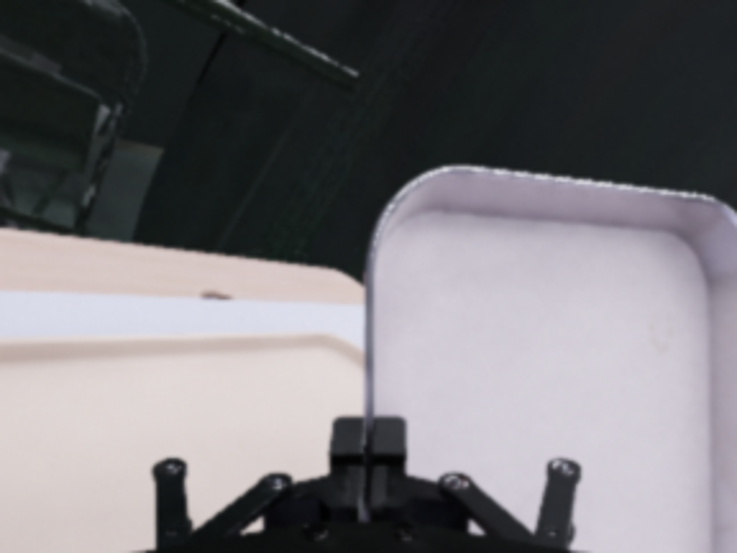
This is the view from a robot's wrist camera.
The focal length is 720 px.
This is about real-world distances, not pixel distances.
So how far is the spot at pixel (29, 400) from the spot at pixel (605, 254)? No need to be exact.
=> 25 cm
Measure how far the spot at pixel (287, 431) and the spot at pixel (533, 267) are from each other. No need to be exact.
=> 24 cm
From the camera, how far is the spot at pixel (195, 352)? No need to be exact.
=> 43 cm
